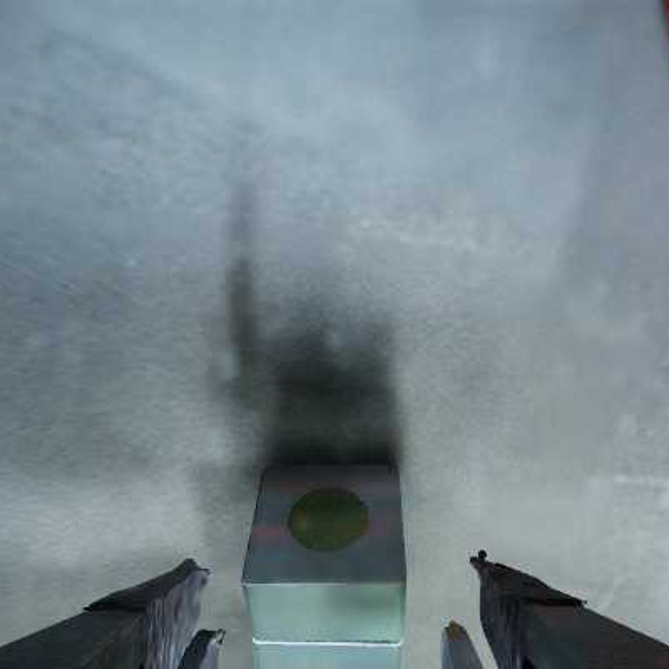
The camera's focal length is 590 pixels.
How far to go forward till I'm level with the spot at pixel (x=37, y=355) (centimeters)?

around 2.1 centimeters

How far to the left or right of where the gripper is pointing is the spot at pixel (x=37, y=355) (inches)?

left by 2.9 inches

